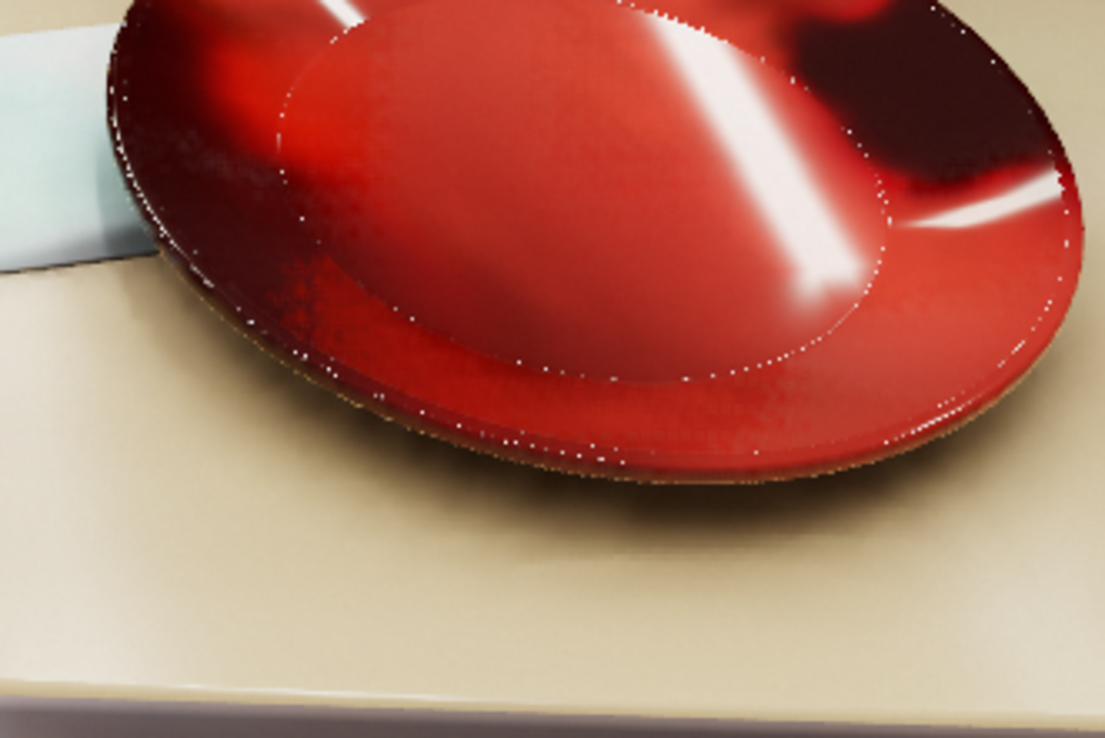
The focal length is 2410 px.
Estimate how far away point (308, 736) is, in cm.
50.9
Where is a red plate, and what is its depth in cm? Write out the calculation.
Pixel: (472, 145)
Endpoints: (110, 50), (1074, 291)
Apparent span = √((1074 − 110)² + (291 − 50)²) = 994 px
Real span ≈ 25.4 cm
Distance from the camera = focal length × real span / apparent span = 2410 × 25.4 / 994 = 61.6 cm
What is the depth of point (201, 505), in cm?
54.5
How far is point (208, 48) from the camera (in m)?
0.657
